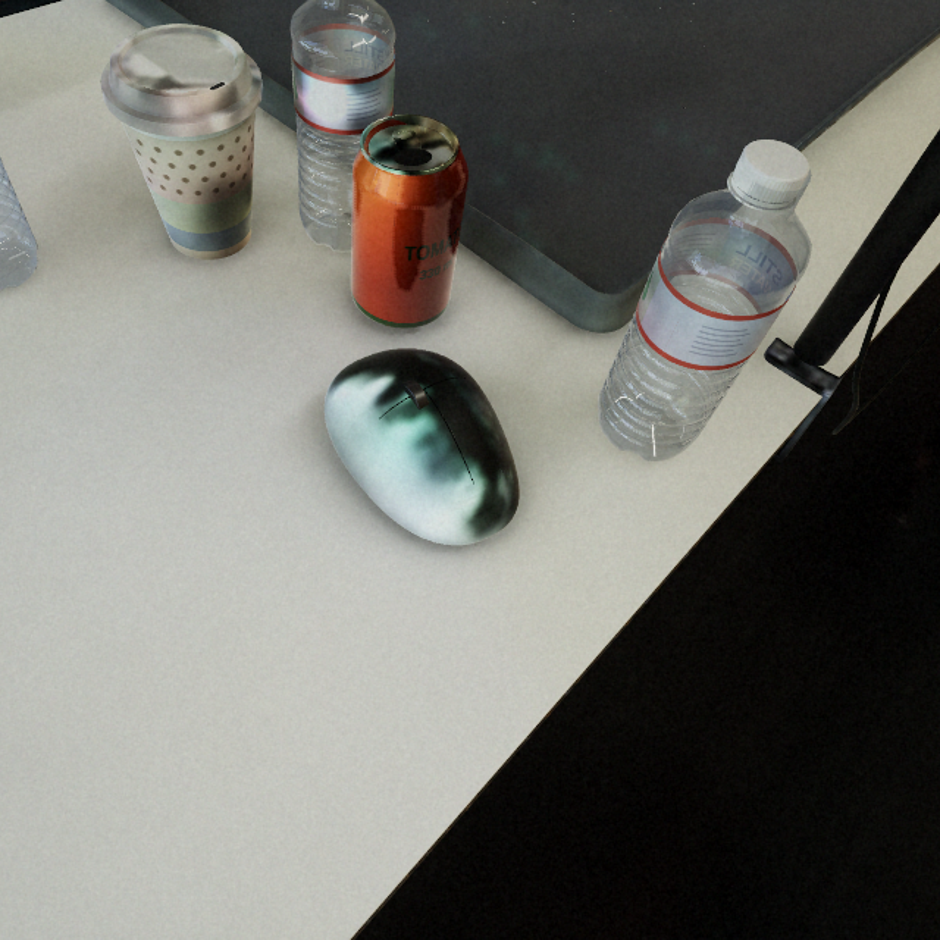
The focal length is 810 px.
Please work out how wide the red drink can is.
About 2.6 in

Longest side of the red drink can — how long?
About 5.0 in

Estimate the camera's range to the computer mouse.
About 17.0 in

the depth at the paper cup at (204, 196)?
About 20.2 in

